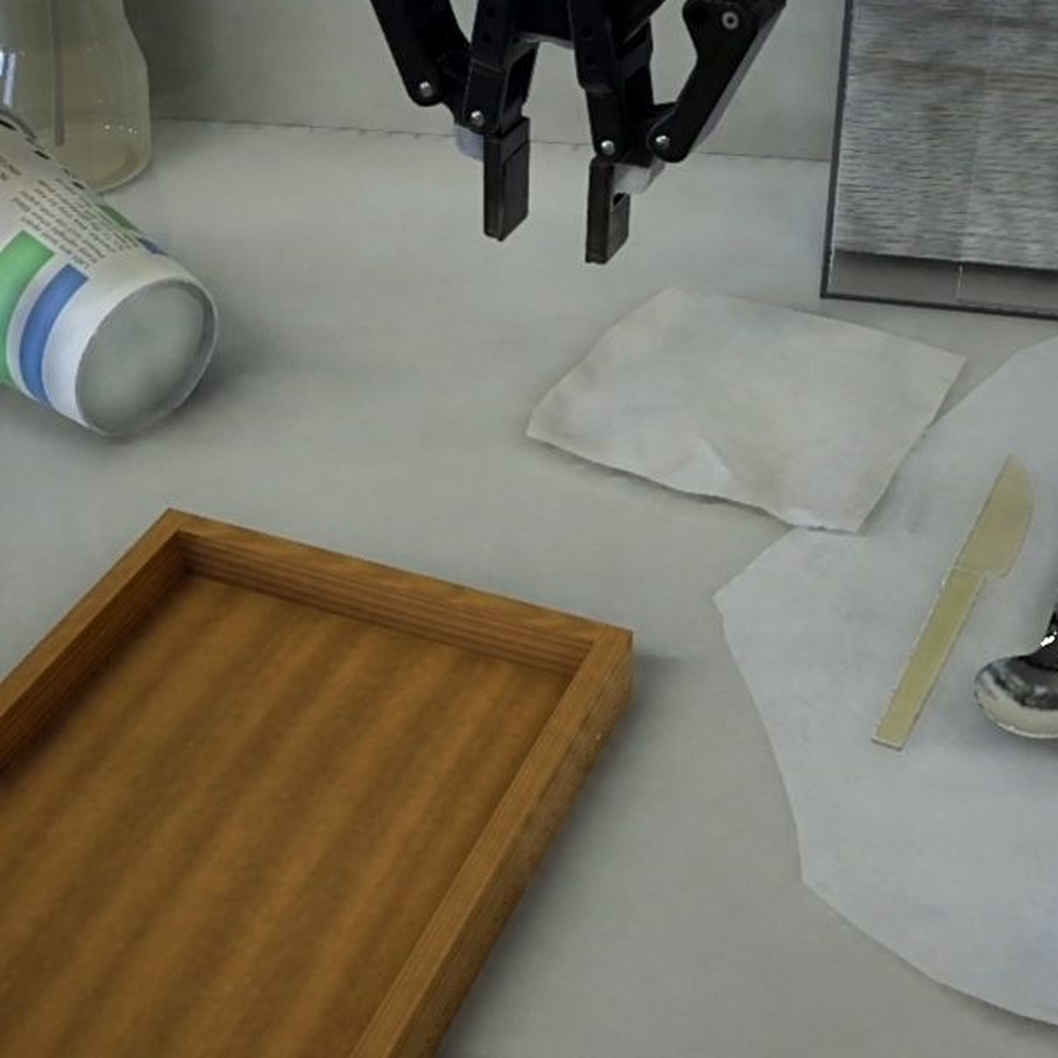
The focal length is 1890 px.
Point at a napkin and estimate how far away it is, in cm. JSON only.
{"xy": [764, 400], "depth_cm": 66.8}
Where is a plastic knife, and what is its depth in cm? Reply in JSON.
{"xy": [999, 524], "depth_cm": 61.0}
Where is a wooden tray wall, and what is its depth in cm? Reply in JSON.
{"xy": [398, 601], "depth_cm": 54.6}
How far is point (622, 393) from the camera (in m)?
0.671
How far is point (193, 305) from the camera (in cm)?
64.4
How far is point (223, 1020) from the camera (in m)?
0.440
